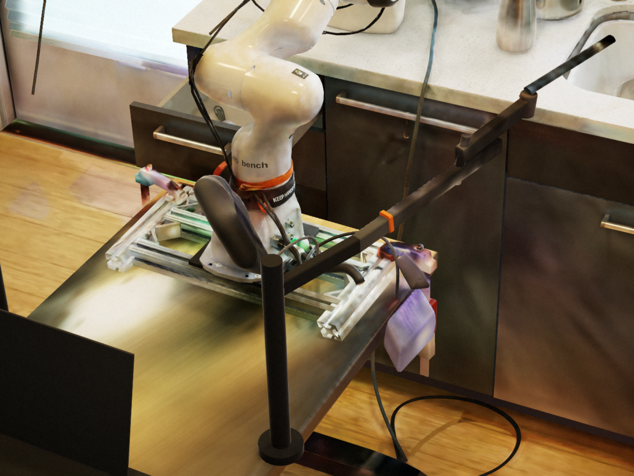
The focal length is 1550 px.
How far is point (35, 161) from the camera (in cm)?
465.8
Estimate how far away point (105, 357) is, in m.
2.305
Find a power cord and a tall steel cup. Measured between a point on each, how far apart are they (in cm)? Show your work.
Power cord: at (434, 6), depth ≈ 343.2 cm
Tall steel cup: at (513, 30), depth ≈ 324.7 cm
Difference in the image plane ≈ 17.1 cm
Depth difference = 343.2 - 324.7 = 18.5 cm
Total distance = √(difference in the image plane² + depth difference²) = √(17.1² + 18.5²) = 25.2 cm
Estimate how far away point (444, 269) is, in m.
3.476
